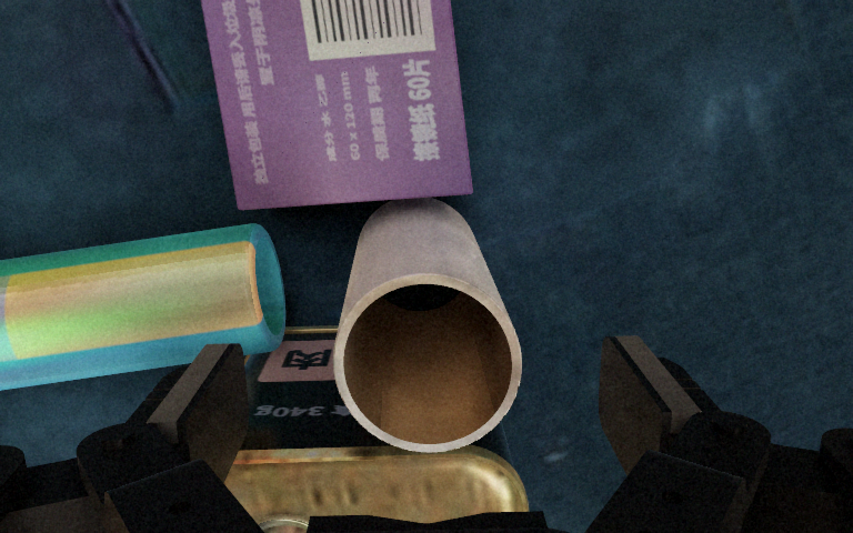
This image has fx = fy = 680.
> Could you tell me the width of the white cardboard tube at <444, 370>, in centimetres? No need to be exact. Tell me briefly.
In reality, the white cardboard tube at <444, 370> is 4 centimetres wide.
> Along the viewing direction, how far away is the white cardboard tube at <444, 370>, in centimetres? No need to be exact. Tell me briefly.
In camera coordinates, the white cardboard tube at <444, 370> has a depth of 21 centimetres.
